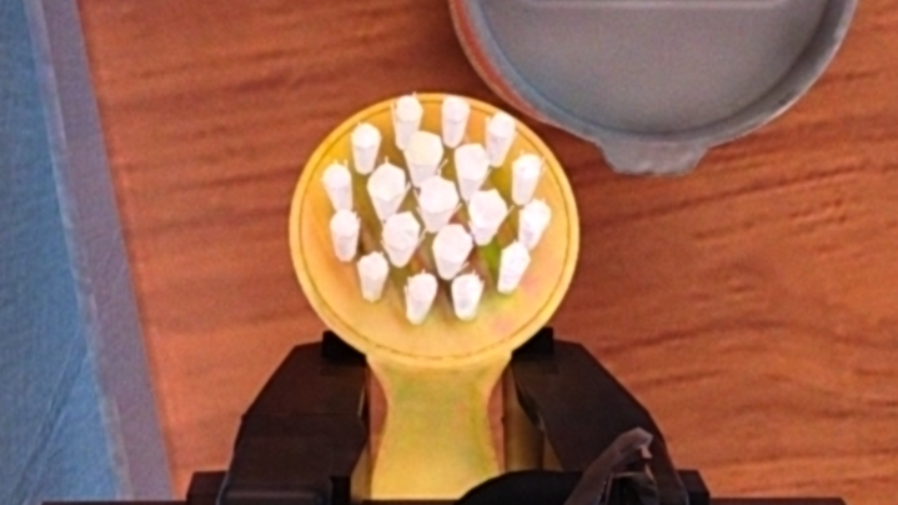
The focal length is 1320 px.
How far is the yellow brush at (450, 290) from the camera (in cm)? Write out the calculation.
Physical size ≈ 3.7 cm
Edge pixels: (332, 329), (578, 248)
Apparent size = sqrt((578 - 332)^2 + (329 - 248)^2) = 259 px
Depth = focal length * physical size / apparent size = 1320 * 3.7 / 259 = 18.9 cm
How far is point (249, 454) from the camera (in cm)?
15.7
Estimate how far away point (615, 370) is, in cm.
29.5
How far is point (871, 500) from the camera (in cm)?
29.5
